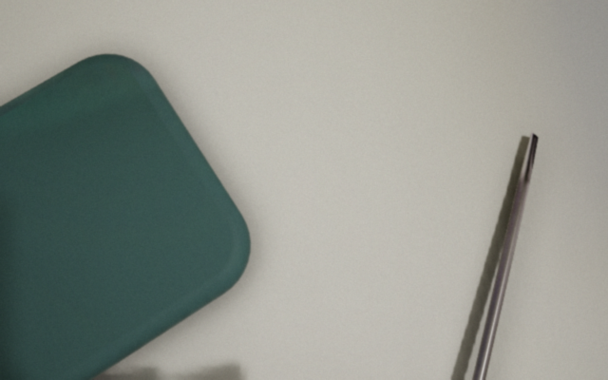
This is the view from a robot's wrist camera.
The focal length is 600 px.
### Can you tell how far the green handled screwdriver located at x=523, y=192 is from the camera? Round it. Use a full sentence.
The depth of the green handled screwdriver located at x=523, y=192 is 16 cm.

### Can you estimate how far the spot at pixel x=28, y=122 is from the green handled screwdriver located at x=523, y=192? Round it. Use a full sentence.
Measured point to point, the green handled screwdriver located at x=523, y=192 and the spot at pixel x=28, y=122 are 14 cm apart.

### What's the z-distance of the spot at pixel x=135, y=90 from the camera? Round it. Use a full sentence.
From where the picture was taken, the spot at pixel x=135, y=90 is about 16 cm away.

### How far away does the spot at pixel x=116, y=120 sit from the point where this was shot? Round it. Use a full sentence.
The range from the camera to the spot at pixel x=116, y=120 is 16 cm.

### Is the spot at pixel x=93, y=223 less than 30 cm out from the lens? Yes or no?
yes

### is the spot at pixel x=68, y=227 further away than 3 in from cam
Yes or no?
yes

